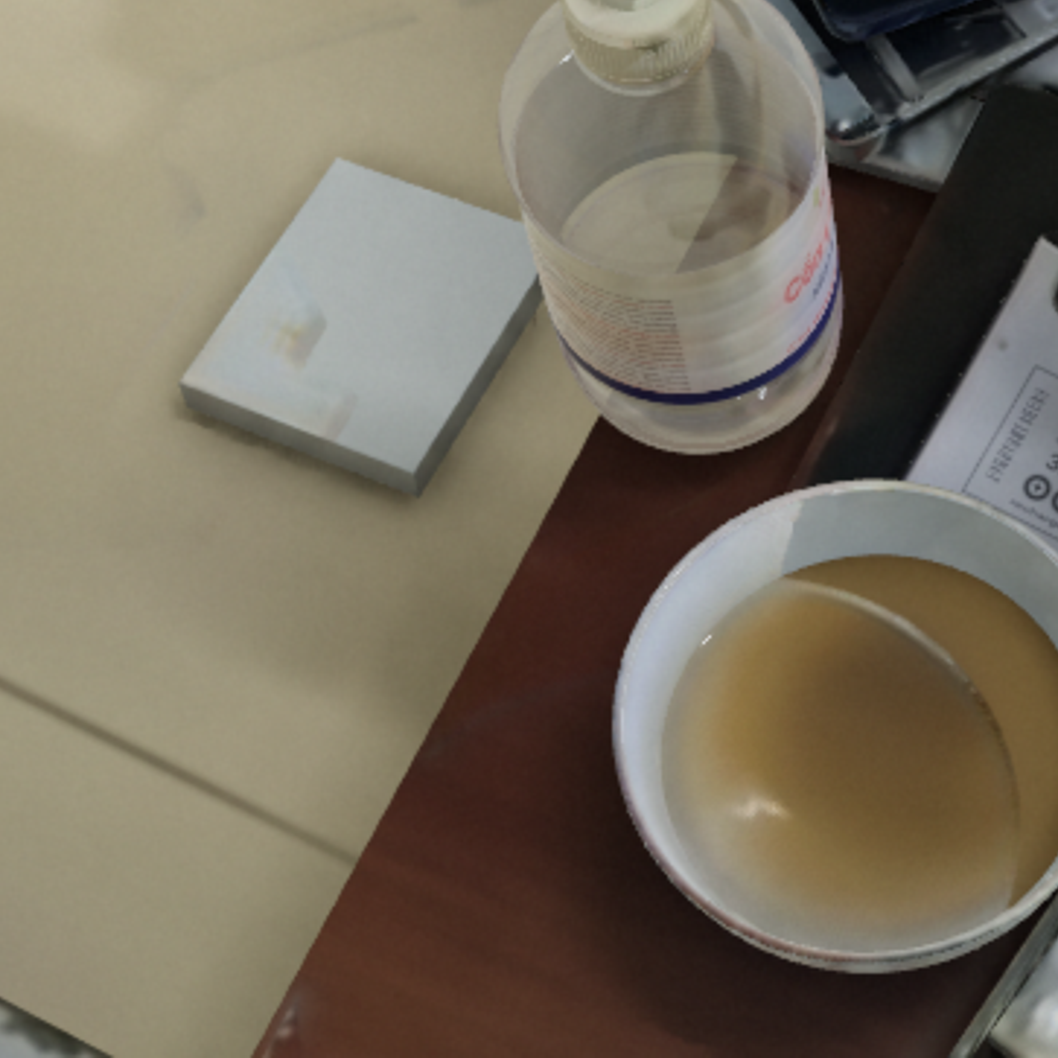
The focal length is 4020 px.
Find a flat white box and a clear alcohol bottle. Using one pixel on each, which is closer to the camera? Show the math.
Flat white box: pixel (357, 348), depth ≈ 109.4 cm
Clear alcohol bottle: pixel (689, 193), depth ≈ 84.1 cm
Comparison: 84.1 < 109.4
Answer: clear alcohol bottle
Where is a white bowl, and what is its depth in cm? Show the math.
Pixel: (890, 779)
Edges: (694, 900), (1049, 545)
Span in pixels = √((1049 − 694)² + (900 − 545)²) = 502 px
Actual span ≈ 11.0 cm
Depth = focal length × actual span / span in pixels = 4020 × 11.0 / 502 = 88.1 cm
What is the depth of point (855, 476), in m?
0.95
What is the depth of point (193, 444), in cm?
110.0
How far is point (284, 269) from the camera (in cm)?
110.3
